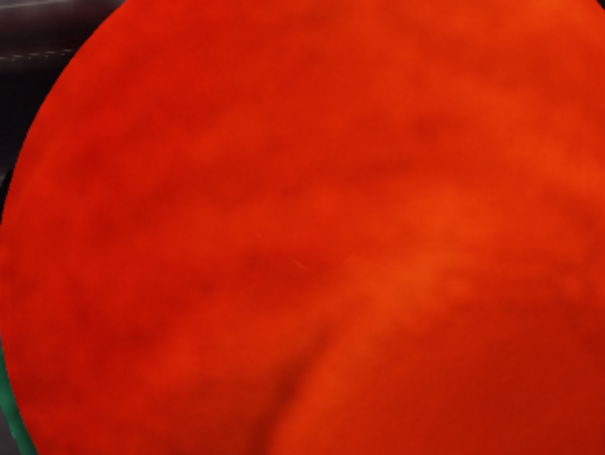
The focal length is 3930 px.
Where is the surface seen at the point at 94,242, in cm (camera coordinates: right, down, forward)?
(-2.2, 0.2, 41.1)

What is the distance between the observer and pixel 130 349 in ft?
1.334

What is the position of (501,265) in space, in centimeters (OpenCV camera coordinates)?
(2.0, 0.4, 40.0)

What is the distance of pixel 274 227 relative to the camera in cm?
39.9

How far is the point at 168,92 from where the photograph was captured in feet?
1.349

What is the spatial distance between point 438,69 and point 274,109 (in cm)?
1.7

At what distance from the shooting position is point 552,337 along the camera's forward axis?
1.332 ft

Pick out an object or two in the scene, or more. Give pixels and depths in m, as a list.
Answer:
- red toy tomato (491, 301): 0.401 m

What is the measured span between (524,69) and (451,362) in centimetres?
3.1

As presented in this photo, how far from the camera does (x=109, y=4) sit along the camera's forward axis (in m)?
0.493

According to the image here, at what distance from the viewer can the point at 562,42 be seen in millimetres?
411

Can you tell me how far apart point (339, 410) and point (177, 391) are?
0.017m

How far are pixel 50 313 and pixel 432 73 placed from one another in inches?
1.93

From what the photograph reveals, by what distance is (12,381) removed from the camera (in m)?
0.429

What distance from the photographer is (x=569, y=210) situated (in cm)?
40.3
